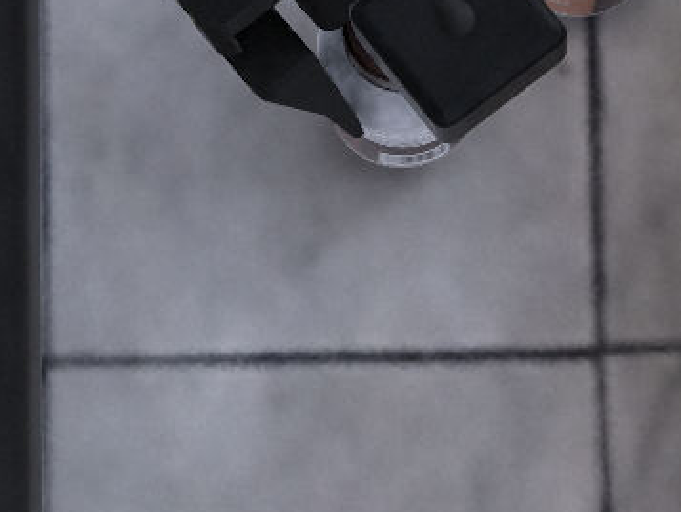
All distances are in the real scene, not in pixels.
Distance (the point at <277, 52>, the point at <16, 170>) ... 11.4 centimeters.
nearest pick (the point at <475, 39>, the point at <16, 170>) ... The point at <475, 39>.
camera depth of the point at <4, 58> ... 67.6 centimeters.
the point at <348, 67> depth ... 65.3 centimeters.
